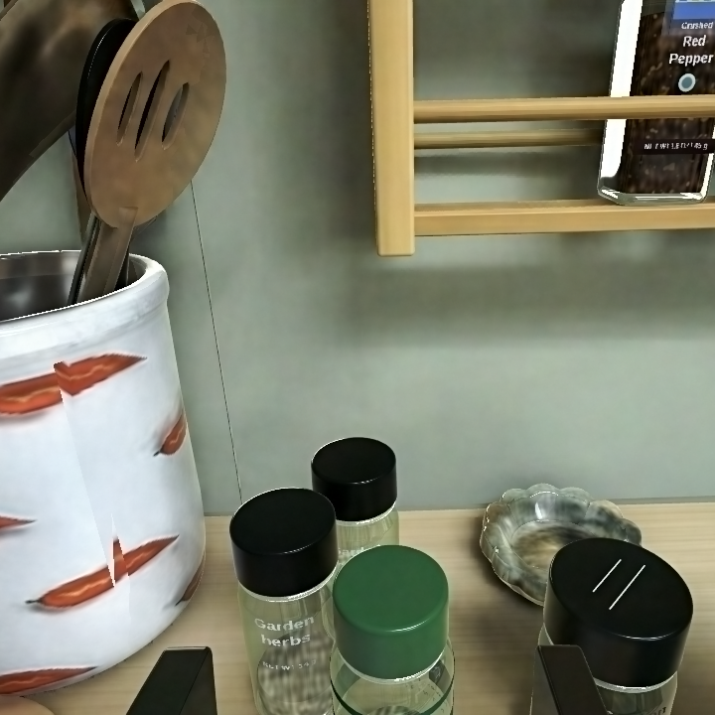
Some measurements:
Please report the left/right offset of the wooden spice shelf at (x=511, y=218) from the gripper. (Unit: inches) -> The side offset from the fingertips to the wooden spice shelf at (x=511, y=218) works out to 2.1 in to the right.
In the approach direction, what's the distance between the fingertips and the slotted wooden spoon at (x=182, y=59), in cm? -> Along the tool axis, the slotted wooden spoon at (x=182, y=59) sits beyond the tool tip by 13.4 cm.
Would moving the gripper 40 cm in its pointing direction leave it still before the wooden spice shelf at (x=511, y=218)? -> No
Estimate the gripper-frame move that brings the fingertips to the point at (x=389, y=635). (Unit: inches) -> Using the gripper's own axes, the move from the fingertips to the point at (x=389, y=635) is 0.1 in to the right, 1.5 in down and 2.1 in forward.
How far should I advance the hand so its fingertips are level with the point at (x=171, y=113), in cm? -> Along the gripper's pointing direction, the point at (x=171, y=113) lies ahead of the fingertips by 19.5 cm.
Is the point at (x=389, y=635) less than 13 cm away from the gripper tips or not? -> Yes
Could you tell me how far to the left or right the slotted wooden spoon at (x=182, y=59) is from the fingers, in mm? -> The left/right gap between the gripper fingers and the slotted wooden spoon at (x=182, y=59) measures 71 mm to the left.
